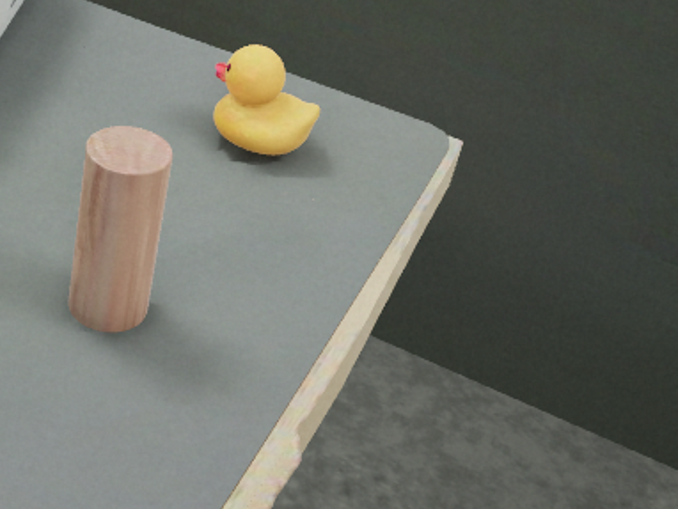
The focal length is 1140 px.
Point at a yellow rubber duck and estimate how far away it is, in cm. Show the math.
Location: (256, 78)
Edges: (224, 62), (293, 150)
Span in pixels = √((293 − 224)² + (150 − 62)²) = 112 px
True span ≈ 7.7 cm
Depth = focal length × true span ÷ span in pixels = 1140 × 7.7 ÷ 112 = 78.4 cm
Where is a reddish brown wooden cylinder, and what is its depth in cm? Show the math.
Location: (102, 243)
Edges: (108, 331), (131, 127)
Span in pixels = √((131 − 108)² + (331 − 127)²) = 205 px
True span ≈ 11.2 cm
Depth = focal length × true span ÷ span in pixels = 1140 × 11.2 ÷ 205 = 62.3 cm
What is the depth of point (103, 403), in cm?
56.9
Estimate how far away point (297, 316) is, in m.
0.648
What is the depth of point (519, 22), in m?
1.490
